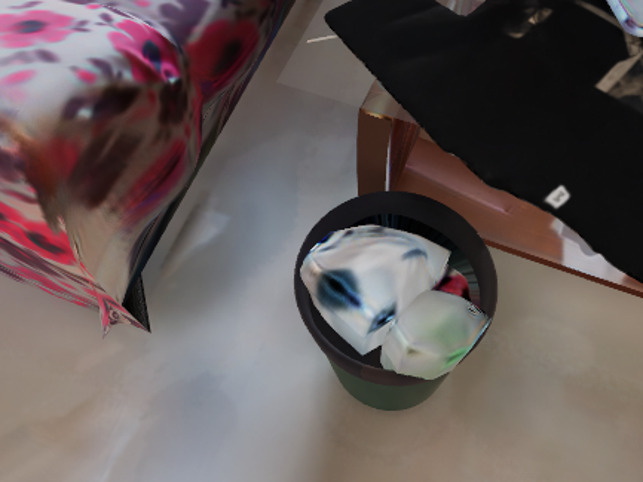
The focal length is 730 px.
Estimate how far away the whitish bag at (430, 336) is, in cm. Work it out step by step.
Real span: about 9.2 cm
Edge pixels: (399, 314), (461, 359)
Apparent span = sqrt((461 - 399)^2 + (359 - 314)^2) = 77 px
Depth = focal length * real span / apparent span = 730 * 9.2 / 77 = 87.2 cm
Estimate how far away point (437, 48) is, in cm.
95.6
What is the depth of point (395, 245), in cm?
96.6
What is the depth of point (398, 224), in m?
1.075
